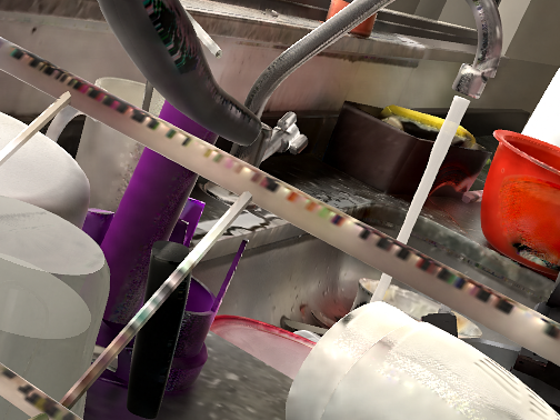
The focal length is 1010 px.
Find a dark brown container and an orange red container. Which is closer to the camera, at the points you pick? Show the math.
Dark brown container: pixel (403, 169), depth ≈ 114.8 cm
Orange red container: pixel (559, 205), depth ≈ 101.3 cm
Comparison: 101.3 < 114.8
Answer: orange red container
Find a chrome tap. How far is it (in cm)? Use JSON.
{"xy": [483, 16], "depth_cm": 77.6}
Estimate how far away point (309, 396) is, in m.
0.480
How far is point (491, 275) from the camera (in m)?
1.095
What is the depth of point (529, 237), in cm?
104.0
